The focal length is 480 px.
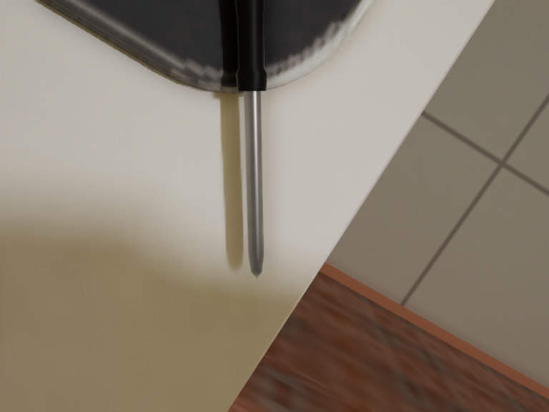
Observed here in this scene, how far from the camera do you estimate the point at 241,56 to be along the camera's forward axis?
83 millimetres

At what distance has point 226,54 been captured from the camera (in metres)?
0.089

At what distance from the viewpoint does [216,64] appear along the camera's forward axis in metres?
0.089

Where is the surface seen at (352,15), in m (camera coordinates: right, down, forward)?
(0.014, -0.035, 0.087)

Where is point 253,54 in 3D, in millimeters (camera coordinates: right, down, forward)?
(-4, -26, 83)

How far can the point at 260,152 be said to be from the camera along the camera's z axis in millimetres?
88

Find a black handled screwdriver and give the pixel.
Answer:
(252, 24)

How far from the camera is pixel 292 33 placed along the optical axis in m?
0.088

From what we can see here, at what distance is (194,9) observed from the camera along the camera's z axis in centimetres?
8.7

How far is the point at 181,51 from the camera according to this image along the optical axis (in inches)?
3.48

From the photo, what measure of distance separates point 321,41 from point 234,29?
0.016 metres

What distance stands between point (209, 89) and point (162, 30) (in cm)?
1.3

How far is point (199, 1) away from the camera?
0.086 m
